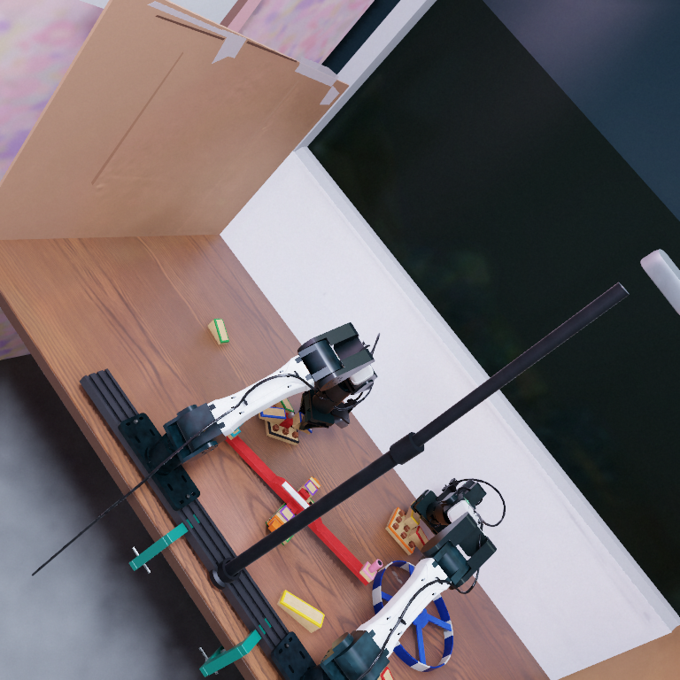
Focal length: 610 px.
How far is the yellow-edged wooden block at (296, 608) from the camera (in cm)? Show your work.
Real span ≈ 10.0 cm
Edges: (279, 598), (321, 625)
Span in the image = sqrt((321 - 279)^2 + (625 - 598)^2) = 50 px
Depth = focal length * real span / span in the image = 610 * 10.0 / 50 = 122.0 cm
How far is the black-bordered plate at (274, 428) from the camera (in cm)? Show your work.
Real span ≈ 9.1 cm
Edges: (265, 426), (298, 437)
Span in the image = sqrt((298 - 265)^2 + (437 - 426)^2) = 35 px
Depth = focal length * real span / span in the image = 610 * 9.1 / 35 = 158.6 cm
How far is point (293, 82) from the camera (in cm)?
151.3
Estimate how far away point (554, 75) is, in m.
1.61
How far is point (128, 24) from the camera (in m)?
1.04
